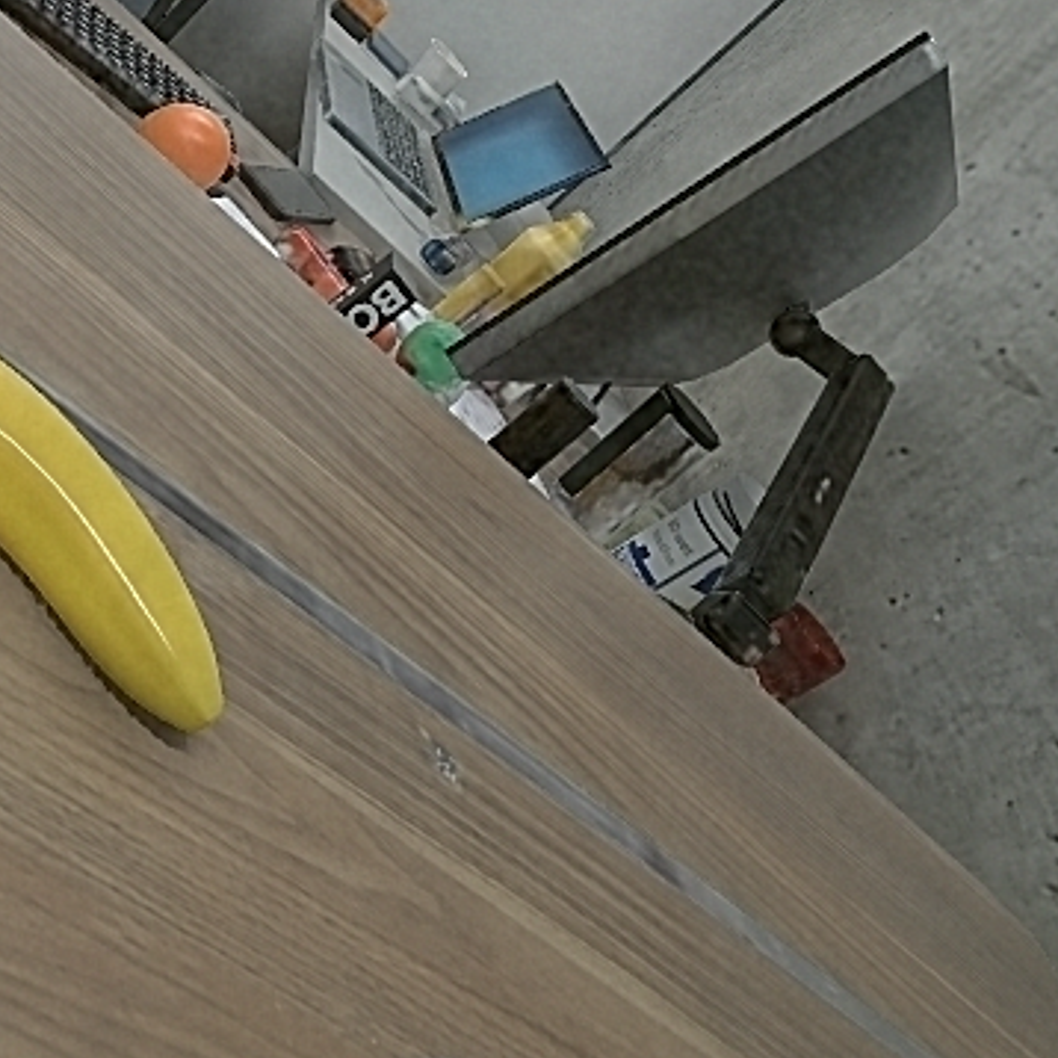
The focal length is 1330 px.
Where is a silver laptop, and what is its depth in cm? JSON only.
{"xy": [497, 172], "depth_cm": 183.3}
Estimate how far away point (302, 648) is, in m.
0.44
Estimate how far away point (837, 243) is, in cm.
100.3
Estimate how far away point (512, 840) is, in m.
0.46
